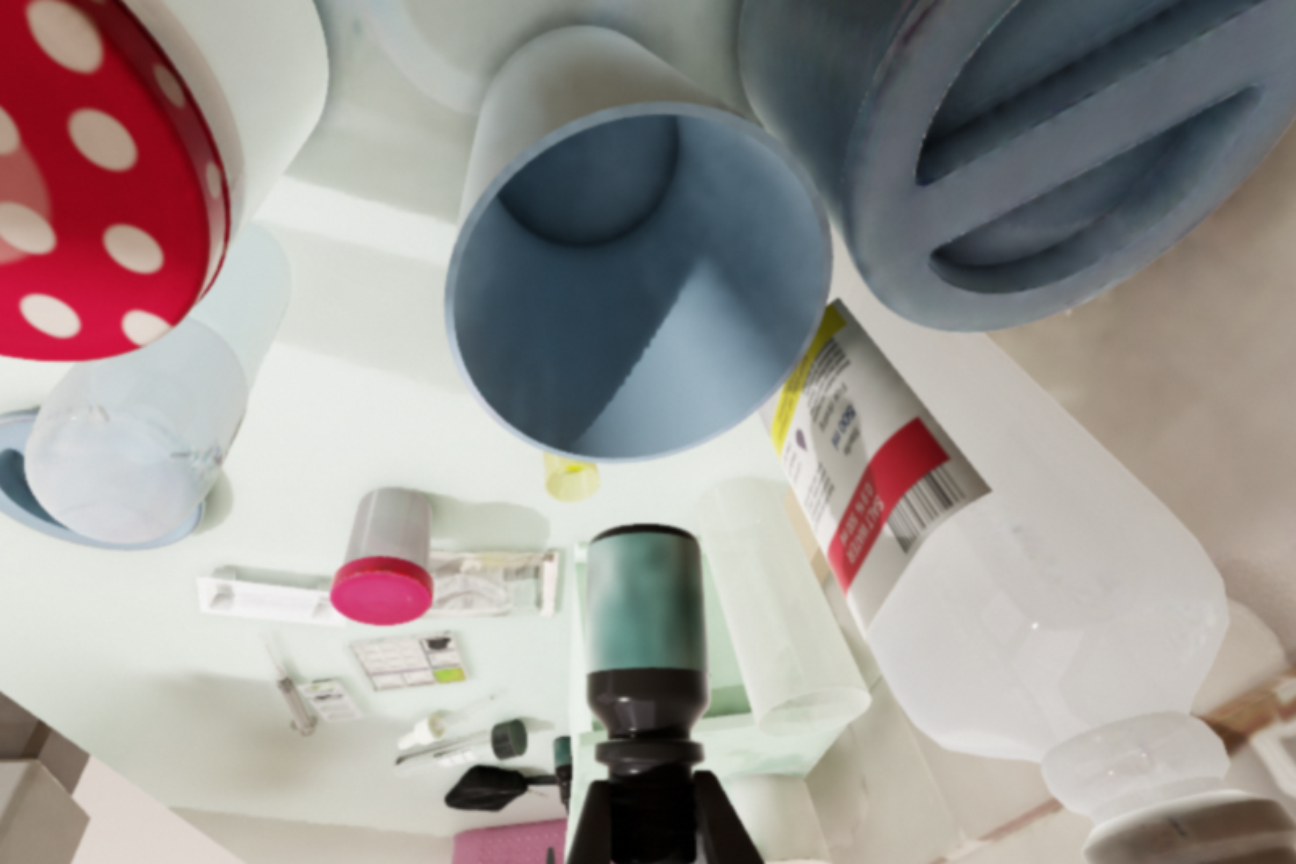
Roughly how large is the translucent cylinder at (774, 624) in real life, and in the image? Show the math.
True span ≈ 13.7 cm
Opposite edges: (712, 488), (823, 731)
Span in pixels = √((823 - 712)² + (731 - 488)²) = 267 px
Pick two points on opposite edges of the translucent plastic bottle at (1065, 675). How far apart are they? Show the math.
True span ≈ 6.7 cm
Opposite edges: (987, 757), (1197, 540)
Span in pixels = √((1197 - 987)² + (757 - 540)²) = 302 px
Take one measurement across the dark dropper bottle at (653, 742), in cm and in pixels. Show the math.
True span ≈ 1.8 cm
Opposite edges: (598, 742), (701, 742)
Span in pixels = 701 - 598 = 103 px
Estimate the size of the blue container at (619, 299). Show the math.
True span ≈ 9.3 cm
Opposite edges: (601, 464), (680, 72)
Span in pixels = √((680 - 601)² + (464 - 72)²) = 400 px
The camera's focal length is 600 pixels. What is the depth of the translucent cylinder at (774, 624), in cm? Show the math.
Depth = focal length × true span / span in pixels = 600 × 13.7 / 267 = 30.8 cm
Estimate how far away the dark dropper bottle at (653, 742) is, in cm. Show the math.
Depth = focal length × true span / span in pixels = 600 × 1.8 / 103 = 10.5 cm
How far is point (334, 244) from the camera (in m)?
0.230
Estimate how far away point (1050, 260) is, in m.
0.147
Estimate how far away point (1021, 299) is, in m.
0.146
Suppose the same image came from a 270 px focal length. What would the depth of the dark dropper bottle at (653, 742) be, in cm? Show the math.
Depth = focal length × true span / span in pixels = 270 × 1.8 / 103 = 4.7 cm
